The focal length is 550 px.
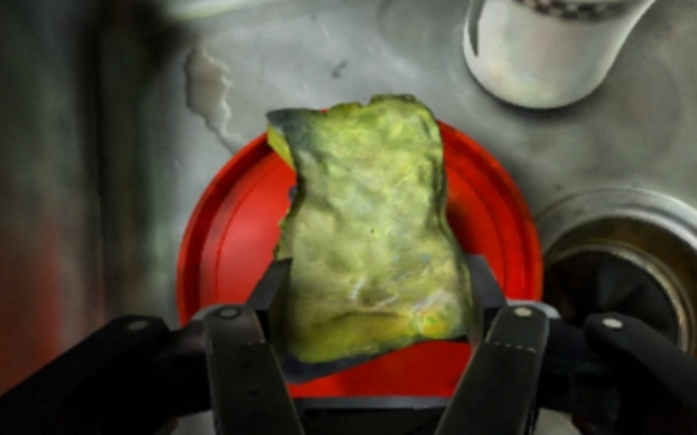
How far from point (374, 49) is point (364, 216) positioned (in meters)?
0.144

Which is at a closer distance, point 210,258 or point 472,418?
point 472,418

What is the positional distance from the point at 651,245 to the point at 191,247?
0.225 meters

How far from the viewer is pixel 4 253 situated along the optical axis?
0.649 feet

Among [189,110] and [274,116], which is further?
[189,110]

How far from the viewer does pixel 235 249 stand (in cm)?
24.8

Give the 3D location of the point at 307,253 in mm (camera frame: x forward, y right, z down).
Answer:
(167, -12, 11)

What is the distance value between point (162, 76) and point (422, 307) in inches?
8.28

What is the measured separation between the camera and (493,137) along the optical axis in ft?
0.889

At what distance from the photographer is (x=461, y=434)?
0.078m

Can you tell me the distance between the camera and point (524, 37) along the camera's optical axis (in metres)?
0.227

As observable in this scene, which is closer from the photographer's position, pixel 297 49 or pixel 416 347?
pixel 416 347

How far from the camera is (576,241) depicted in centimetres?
27.9

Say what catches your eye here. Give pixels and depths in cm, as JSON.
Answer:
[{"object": "yellow green sponge", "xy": [347, 289], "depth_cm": 15.9}]

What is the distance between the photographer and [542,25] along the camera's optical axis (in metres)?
0.214

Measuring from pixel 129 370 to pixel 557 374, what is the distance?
90 mm

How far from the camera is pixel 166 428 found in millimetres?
124

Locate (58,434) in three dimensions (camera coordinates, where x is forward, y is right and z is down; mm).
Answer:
(97, -50, 37)
